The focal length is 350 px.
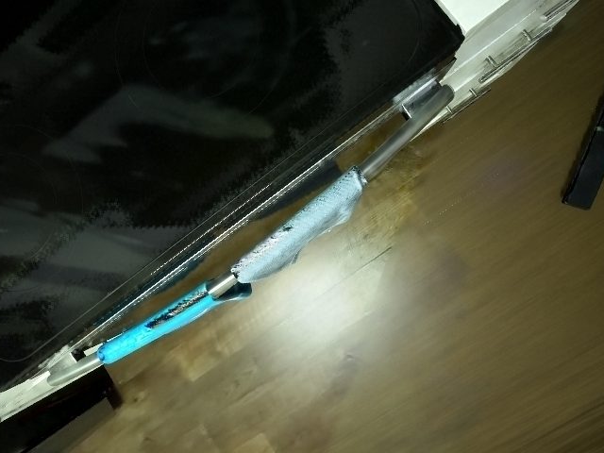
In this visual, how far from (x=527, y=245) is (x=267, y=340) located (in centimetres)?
96.2

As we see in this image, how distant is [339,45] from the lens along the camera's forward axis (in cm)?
40.3

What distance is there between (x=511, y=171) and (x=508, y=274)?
0.346 meters

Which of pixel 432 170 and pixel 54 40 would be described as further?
pixel 432 170

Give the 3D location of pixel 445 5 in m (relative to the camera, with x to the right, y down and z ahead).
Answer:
(0.152, -0.235, 0.387)

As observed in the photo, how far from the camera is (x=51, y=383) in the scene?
20.66 inches

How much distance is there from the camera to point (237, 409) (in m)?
1.360

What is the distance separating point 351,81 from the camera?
1.317 ft

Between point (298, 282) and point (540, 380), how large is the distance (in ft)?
2.826

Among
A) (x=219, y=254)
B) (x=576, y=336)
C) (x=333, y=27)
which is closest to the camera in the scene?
(x=333, y=27)

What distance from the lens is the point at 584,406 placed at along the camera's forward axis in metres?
1.210

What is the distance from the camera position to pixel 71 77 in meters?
0.447

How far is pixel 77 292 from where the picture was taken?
0.449 meters

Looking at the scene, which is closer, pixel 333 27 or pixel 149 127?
pixel 333 27

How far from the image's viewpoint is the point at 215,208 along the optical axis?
0.423m

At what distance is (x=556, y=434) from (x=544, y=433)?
36 millimetres

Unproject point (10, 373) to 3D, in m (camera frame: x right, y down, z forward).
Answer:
(-0.403, 0.203, 0.464)
